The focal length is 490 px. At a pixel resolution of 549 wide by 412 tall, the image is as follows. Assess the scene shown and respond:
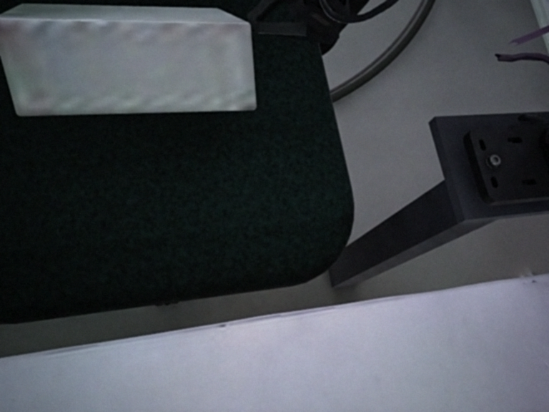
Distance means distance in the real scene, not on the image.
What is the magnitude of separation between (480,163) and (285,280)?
23.3cm

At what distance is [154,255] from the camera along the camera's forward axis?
0.498m

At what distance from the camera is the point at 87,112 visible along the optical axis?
42.0 centimetres

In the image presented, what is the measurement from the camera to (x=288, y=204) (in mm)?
548

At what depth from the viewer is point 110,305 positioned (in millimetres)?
494

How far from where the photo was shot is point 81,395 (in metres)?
0.339

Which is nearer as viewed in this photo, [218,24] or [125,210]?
[218,24]

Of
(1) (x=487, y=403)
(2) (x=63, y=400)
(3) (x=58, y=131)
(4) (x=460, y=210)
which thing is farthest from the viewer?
(3) (x=58, y=131)

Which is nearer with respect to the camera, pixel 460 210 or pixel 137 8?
pixel 460 210

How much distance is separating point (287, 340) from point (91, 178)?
26.8 cm

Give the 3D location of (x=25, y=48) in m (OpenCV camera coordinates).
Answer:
(-0.195, -0.123, 0.387)

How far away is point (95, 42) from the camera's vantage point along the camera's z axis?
39.9 cm

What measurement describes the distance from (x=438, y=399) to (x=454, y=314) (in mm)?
72

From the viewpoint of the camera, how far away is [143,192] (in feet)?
1.688

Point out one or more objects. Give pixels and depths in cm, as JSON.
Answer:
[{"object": "white box", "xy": [108, 48], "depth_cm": 40.3}]

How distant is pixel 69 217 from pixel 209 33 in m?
0.227

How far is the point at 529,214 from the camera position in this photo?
46.6 centimetres

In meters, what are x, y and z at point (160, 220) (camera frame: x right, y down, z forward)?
(-0.117, 0.015, 0.509)
